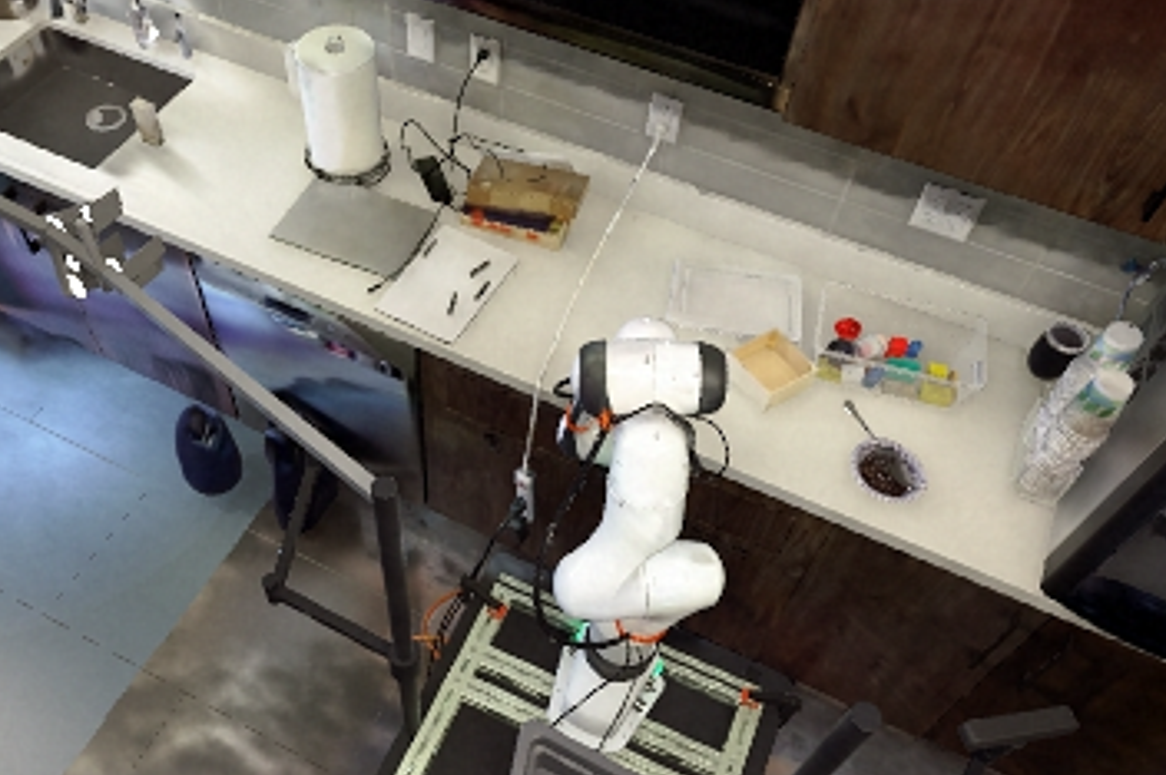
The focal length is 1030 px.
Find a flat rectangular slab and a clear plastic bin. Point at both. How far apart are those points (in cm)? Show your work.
Flat rectangular slab: pixel (382, 246), depth ≈ 232.0 cm
Clear plastic bin: pixel (892, 312), depth ≈ 215.7 cm
Gap in the image plane ≈ 110.3 cm
Depth gap = 232.0 - 215.7 = 16.3 cm
Distance = sqrt(gap in the image plane^2 + depth gap^2) = sqrt(110.3^2 + 16.3^2) = 111.5 cm
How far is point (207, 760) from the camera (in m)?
2.50
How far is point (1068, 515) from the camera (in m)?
1.89
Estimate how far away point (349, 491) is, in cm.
295.0
